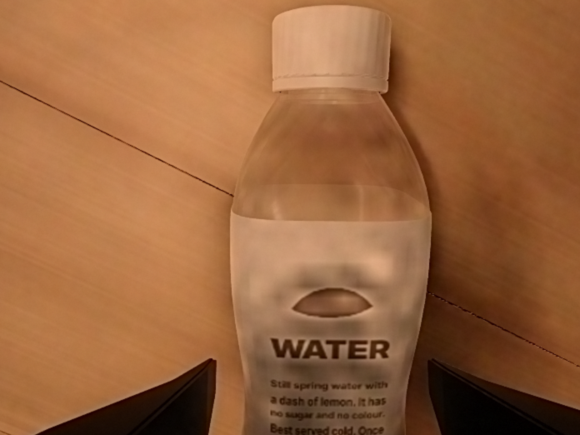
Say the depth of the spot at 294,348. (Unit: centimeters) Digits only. 10.8
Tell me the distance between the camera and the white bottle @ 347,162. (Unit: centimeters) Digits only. 9.8
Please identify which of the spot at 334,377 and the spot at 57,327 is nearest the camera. spot at 334,377
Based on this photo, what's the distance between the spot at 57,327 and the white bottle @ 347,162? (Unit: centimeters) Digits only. 14.6
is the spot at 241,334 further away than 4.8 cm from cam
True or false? True
